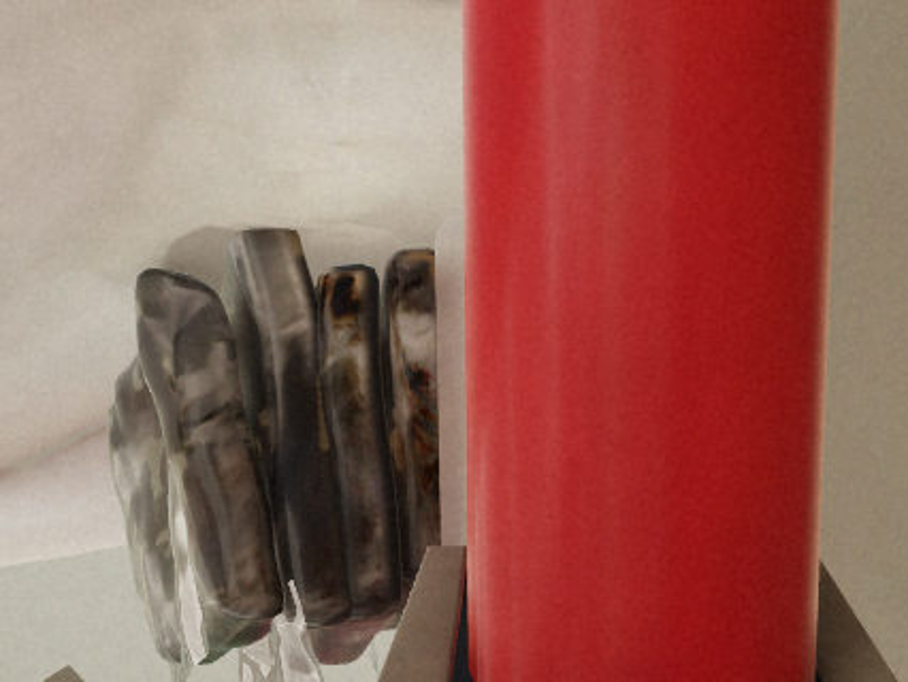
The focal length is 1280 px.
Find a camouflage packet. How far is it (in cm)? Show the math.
Pixel: (186, 371)
Edge pixels: (144, 270), (224, 653)
Apparent size = √((224 - 144)² + (653 - 270)²) = 391 px
Real size ≈ 21.5 cm
Depth = focal length × real size / apparent size = 1280 × 21.5 / 391 = 70.4 cm
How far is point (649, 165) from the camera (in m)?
0.093
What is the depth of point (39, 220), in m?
0.583
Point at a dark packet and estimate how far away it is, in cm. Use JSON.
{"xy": [342, 297], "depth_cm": 69.5}
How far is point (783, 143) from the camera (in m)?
0.094
